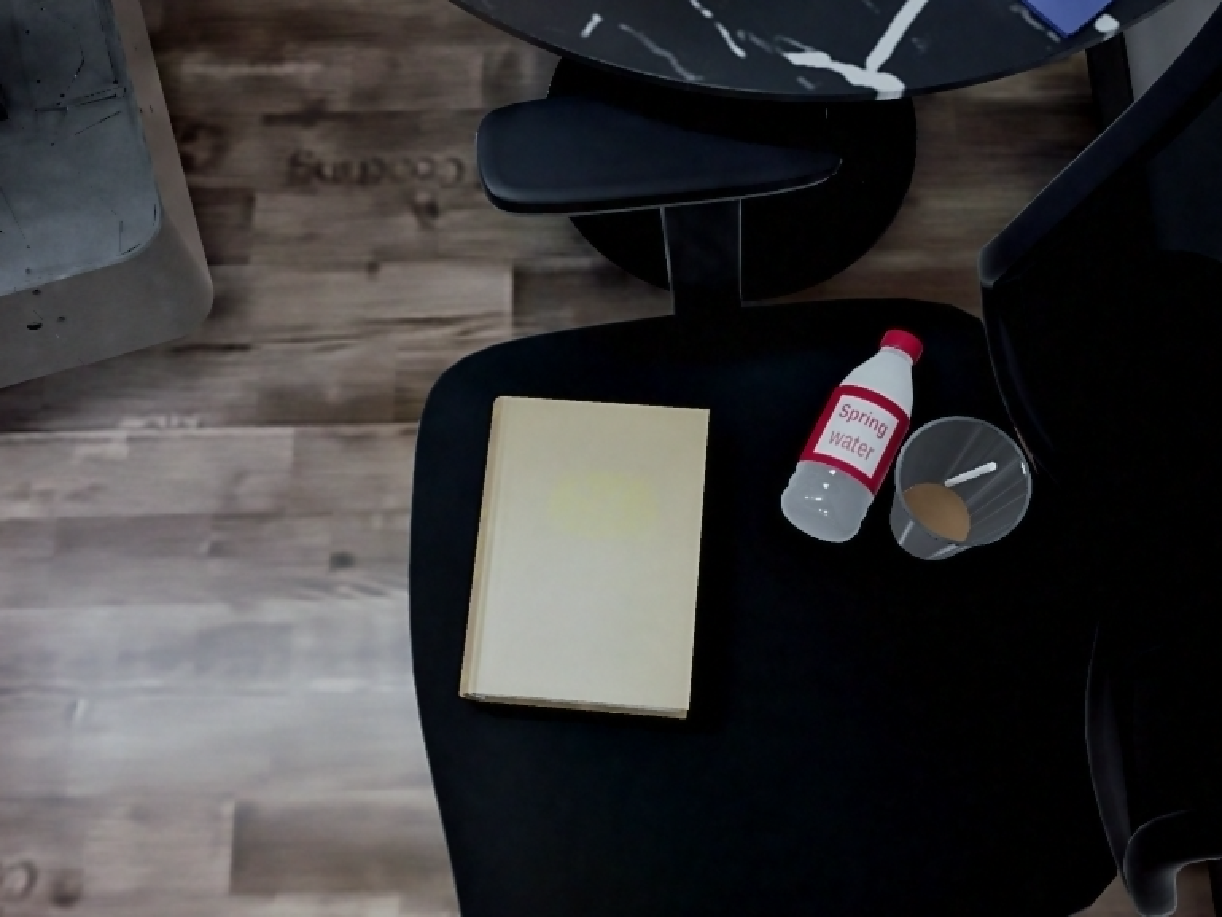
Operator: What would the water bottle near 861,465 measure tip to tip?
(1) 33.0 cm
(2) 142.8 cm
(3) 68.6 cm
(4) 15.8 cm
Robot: 4
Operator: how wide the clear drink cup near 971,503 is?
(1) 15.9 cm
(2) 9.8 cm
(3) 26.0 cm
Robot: 2
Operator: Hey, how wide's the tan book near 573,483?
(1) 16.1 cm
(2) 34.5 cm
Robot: 1
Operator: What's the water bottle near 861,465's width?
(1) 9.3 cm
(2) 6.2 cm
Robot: 2
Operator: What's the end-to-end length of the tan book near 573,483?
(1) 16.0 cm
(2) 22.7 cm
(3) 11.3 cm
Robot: 2
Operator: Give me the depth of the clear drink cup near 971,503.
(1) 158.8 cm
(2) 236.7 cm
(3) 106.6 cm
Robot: 3
